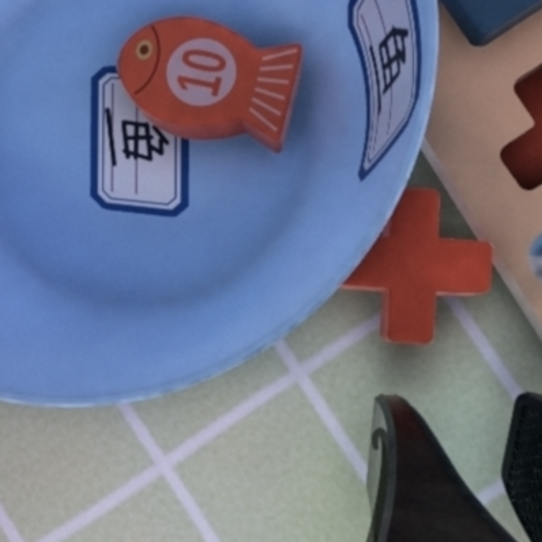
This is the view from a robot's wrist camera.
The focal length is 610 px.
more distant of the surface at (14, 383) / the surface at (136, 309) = surface at (136, 309)
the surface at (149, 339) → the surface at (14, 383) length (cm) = 3
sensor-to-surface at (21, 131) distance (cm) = 15
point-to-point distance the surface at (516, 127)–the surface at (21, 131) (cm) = 11
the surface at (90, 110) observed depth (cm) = 14
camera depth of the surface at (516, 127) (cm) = 14
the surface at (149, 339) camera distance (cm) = 13
